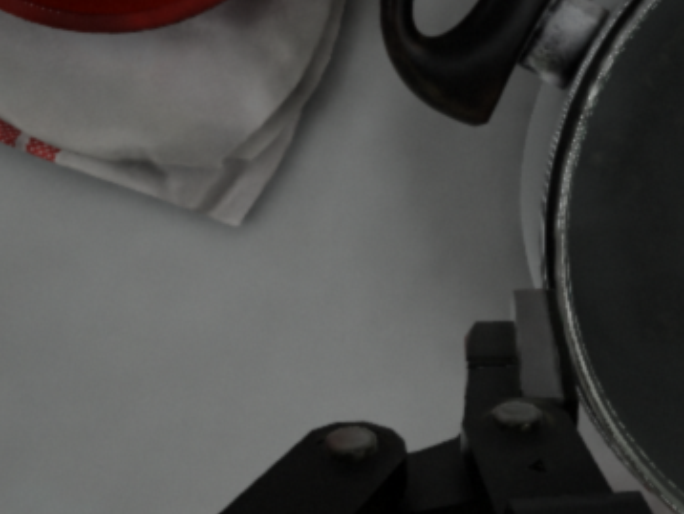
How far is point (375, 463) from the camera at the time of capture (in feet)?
0.384

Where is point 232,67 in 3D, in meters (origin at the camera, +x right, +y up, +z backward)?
(-0.043, 0.074, -0.435)

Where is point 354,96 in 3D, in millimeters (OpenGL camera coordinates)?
(5, 66, -455)

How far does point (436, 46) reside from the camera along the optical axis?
0.342 meters

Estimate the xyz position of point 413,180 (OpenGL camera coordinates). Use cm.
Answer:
(3.0, 3.2, -46.2)

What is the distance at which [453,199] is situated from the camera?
46.3cm

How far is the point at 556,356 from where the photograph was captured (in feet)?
0.463

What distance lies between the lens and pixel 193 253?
0.474 meters

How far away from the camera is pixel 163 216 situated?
471 millimetres

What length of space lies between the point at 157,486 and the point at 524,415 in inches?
15.69

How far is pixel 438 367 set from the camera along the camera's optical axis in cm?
48.1

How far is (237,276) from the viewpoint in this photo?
475 mm

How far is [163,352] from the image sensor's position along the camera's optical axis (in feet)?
1.590

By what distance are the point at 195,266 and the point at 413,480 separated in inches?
14.16
